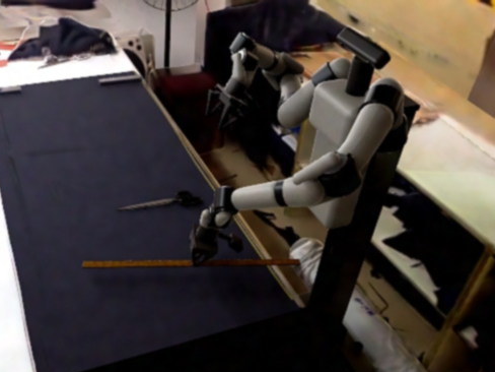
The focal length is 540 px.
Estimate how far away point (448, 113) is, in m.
2.432
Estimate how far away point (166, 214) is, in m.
1.782
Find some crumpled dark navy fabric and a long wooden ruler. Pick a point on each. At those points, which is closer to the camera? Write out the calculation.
Crumpled dark navy fabric: at (82, 37), depth ~ 273.0 cm
Long wooden ruler: at (149, 263), depth ~ 151.9 cm
Depths: 151.9 < 273.0
Closer to the camera: long wooden ruler
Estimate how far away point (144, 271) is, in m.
1.581
